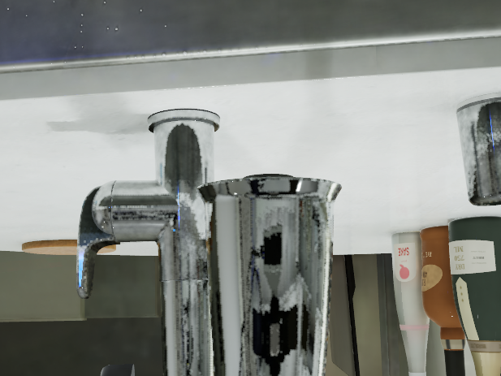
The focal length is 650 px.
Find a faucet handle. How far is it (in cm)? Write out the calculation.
Location: (91, 236)
Opposite edges: (78, 238), (116, 240)
Apparent size = √((116 - 78)² + (240 - 238)²) = 38 px
Actual size ≈ 2.6 cm
Distance = focal length × actual size / apparent size = 650 × 2.6 / 38 = 44.5 cm
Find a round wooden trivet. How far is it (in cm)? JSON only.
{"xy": [60, 249], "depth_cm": 122.8}
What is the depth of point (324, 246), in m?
0.205
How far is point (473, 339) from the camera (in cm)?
98.2
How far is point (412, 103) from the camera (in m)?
0.430
